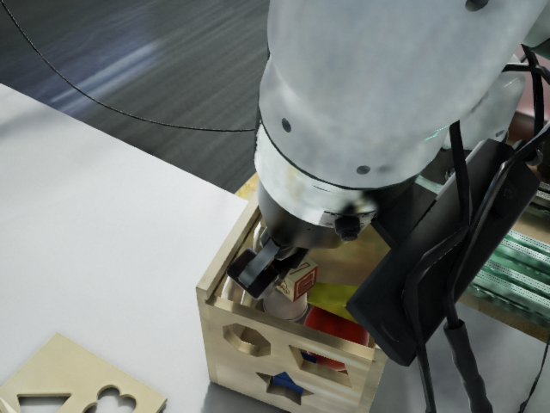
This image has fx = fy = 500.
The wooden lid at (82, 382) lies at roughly 44.7 centimeters from the camera.
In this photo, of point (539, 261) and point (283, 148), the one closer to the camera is point (283, 148).
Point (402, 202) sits 26.4 centimeters from the camera.
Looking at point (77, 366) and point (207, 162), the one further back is point (207, 162).
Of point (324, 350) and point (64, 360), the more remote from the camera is point (64, 360).
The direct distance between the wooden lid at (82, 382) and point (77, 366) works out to 1.8 centimeters.
